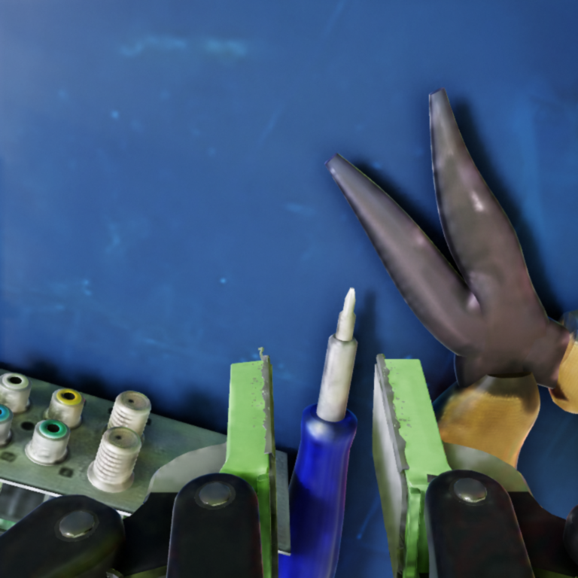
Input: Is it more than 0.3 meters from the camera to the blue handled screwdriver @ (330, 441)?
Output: nope
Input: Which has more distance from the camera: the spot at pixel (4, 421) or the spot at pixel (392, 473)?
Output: spot at pixel (4, 421)
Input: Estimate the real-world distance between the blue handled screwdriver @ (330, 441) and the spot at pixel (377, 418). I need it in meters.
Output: 0.051
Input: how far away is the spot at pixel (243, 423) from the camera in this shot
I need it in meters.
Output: 0.115
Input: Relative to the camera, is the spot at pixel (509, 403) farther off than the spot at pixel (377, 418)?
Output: yep
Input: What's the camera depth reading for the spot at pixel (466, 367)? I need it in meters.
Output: 0.178
